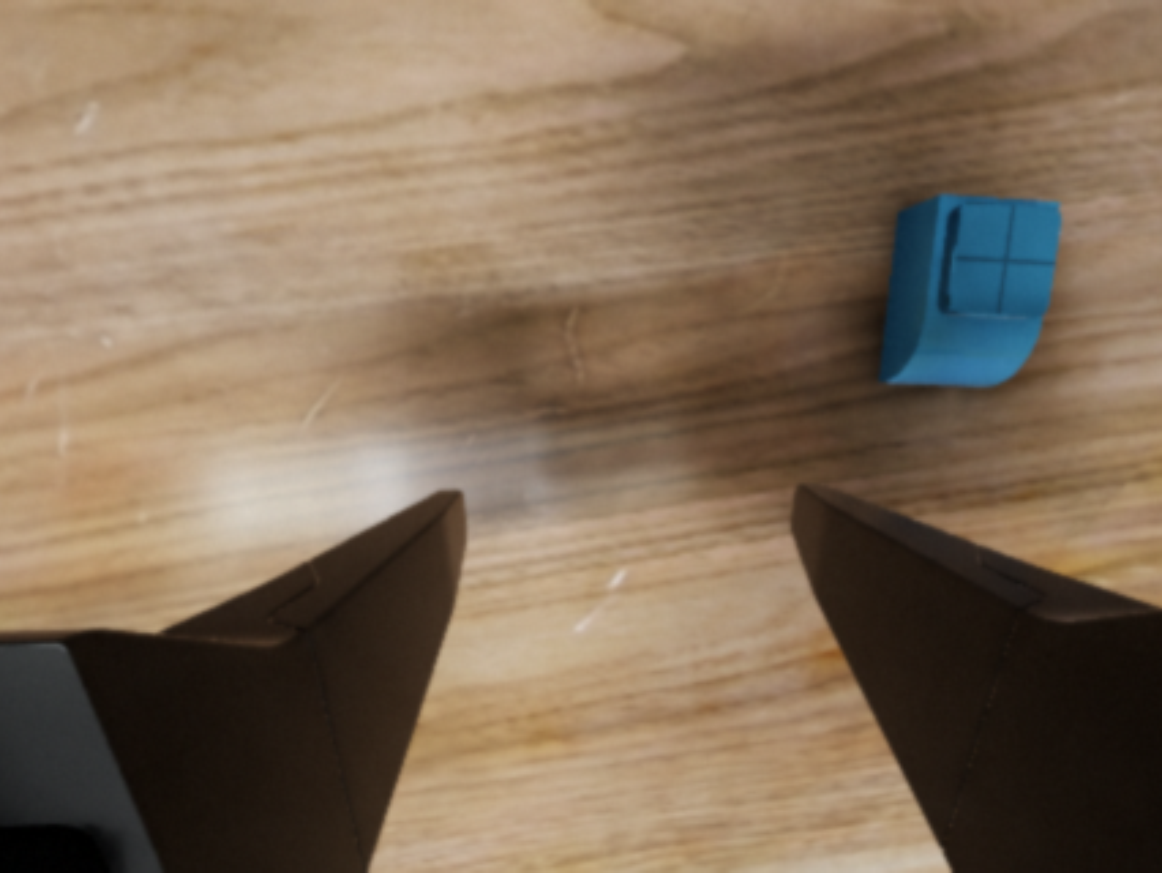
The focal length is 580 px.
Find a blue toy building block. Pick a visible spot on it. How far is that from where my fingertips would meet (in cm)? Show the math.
Where the fingertips would meet: pixel (631, 513), depth ≈ 11.1 cm
Blue toy building block: pixel (975, 293), depth ≈ 14.2 cm
Ahead = object depth - fingertip depth = 14.2 - 11.1 = 3.1 cm
Right of the fingertips ≈ 8.6 cm
Down from the fingertips ≈ -5.0 cm
Straight-line distance = sqrt(ahead^2 + right^2 + down^2) = sqrt(3.1^2 + 8.6^2 + (-5.0)^2) = 10.4 cm
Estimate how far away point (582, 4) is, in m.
0.15
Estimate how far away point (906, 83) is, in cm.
15.6
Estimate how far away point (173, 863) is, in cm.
4.2
